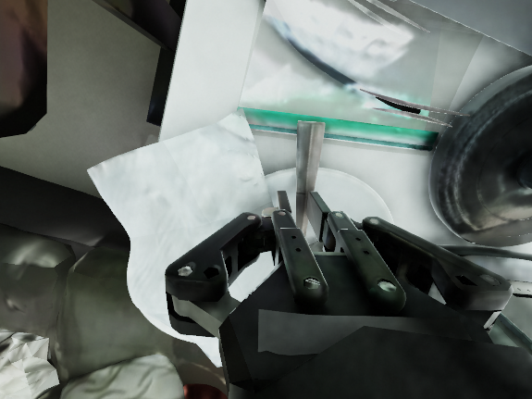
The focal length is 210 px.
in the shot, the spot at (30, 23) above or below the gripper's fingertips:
Above.
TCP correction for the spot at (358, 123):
Right by 5 centimetres / up by 6 centimetres.
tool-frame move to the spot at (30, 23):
Left by 33 centimetres / up by 18 centimetres / forward by 17 centimetres.
